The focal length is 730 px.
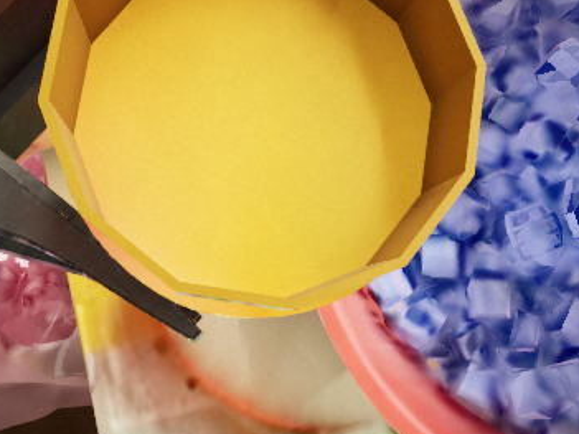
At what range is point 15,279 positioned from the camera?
24.83 inches

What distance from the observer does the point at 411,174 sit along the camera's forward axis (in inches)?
4.92

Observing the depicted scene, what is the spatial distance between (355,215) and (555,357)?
16.1 cm

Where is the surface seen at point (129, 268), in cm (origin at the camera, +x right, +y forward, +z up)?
(-2.6, 11.7, -0.8)

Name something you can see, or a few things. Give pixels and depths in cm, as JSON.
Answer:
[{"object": "yellow cup", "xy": [183, 73], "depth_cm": 12.2}, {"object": "small blue block", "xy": [512, 223], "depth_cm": 25.4}]

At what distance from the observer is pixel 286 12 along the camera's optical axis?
12.6 centimetres

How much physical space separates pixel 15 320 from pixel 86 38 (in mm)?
534

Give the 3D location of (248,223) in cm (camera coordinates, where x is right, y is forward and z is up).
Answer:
(-0.7, 12.0, -0.1)

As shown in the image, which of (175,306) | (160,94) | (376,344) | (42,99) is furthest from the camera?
(376,344)

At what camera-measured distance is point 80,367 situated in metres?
0.462

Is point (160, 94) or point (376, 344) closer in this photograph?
point (160, 94)

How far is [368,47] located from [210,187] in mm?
37

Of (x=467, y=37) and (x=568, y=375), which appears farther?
(x=568, y=375)

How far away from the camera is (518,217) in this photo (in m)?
0.257

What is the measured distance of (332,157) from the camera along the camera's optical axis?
4.87 inches

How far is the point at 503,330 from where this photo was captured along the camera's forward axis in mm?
267

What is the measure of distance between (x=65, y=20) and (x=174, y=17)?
27mm

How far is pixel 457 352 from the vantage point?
0.266 metres
